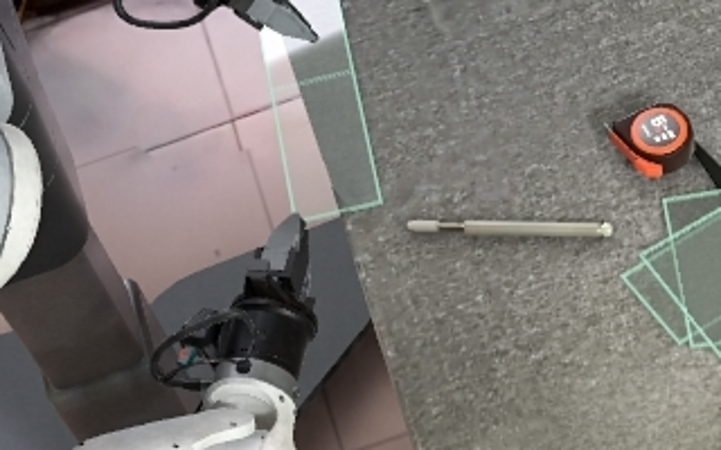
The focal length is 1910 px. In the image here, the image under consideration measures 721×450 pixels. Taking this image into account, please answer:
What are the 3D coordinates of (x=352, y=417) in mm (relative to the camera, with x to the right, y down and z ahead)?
(-11, 259, 2564)

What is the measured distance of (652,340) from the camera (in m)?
1.68

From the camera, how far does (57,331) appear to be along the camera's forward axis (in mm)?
1838

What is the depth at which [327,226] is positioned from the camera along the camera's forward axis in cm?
265.9

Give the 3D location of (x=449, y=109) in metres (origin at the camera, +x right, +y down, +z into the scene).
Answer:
(0.086, -0.112, 1.846)

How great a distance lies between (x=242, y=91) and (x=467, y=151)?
1102 mm

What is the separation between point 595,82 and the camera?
183.1cm

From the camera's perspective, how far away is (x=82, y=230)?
1.70 m

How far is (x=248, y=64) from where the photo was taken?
2.90 meters

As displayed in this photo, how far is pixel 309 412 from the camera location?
8.463 feet

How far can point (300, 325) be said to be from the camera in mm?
1690

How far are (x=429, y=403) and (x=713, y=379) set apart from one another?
0.25 m

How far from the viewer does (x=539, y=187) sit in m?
1.78

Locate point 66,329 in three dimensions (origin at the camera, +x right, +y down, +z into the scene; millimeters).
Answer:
(-283, 101, 1839)
